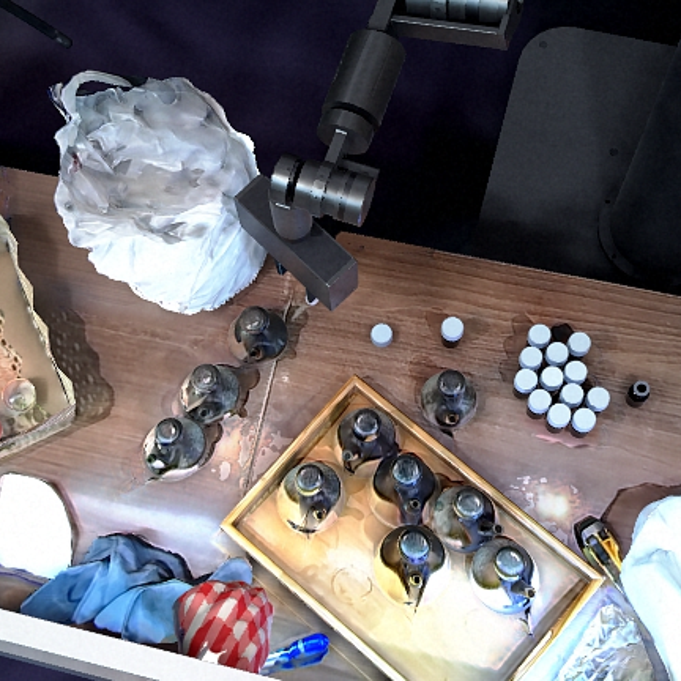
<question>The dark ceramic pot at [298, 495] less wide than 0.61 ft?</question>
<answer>Yes.</answer>
